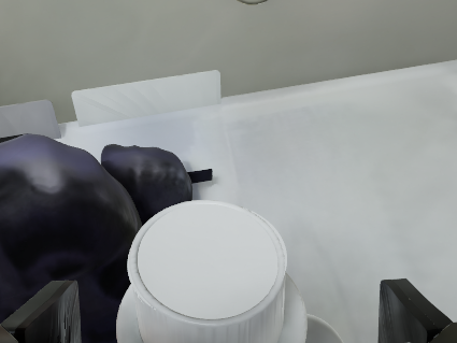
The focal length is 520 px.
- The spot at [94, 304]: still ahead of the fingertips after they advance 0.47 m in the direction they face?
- nope
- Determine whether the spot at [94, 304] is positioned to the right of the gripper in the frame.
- nope
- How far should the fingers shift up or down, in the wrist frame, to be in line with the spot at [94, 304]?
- Moving 0.085 m down aligns it.
